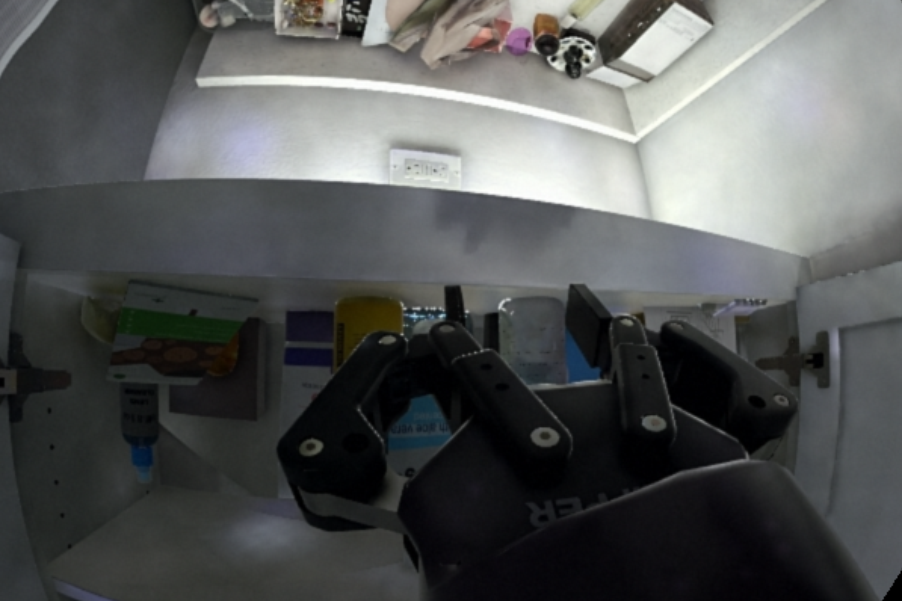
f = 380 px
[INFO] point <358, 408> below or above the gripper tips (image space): Below.
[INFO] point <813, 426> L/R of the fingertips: Right.
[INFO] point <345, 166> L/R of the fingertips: Left.
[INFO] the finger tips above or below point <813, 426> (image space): Above.
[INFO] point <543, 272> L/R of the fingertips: Right.
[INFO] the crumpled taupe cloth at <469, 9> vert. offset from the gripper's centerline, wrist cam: 242 millimetres up.
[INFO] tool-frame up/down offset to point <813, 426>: 175 millimetres down.
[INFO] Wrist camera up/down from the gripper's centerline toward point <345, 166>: Up.
